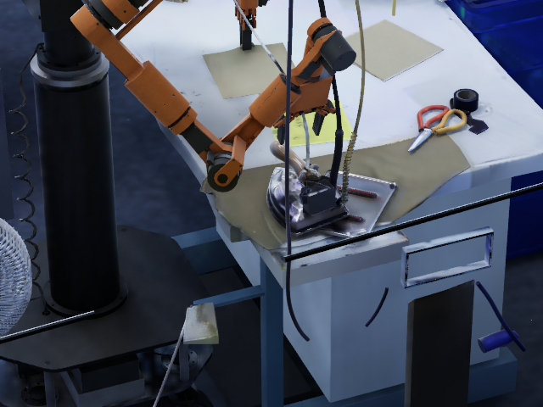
Query: From the camera, how far is the scissors @ x=438, y=129? Tell me briefly.
Result: About 461 centimeters.
Query: The white fan @ x=8, y=275: less than 190 centimeters from camera? True or false?
Result: false
Query: Let me know the depth of the yellowish hose @ x=352, y=145. Tell me briefly.
Result: Approximately 421 centimeters.
Query: Give me the direct distance from the white fan @ x=8, y=275 to the brown mat @ x=442, y=163. Answer in a sentence.
Result: The distance is about 97 centimeters.
Query: Let me know the depth of the black hose @ x=336, y=155. Answer in a sentence.
Result: I'd say 422 centimeters.
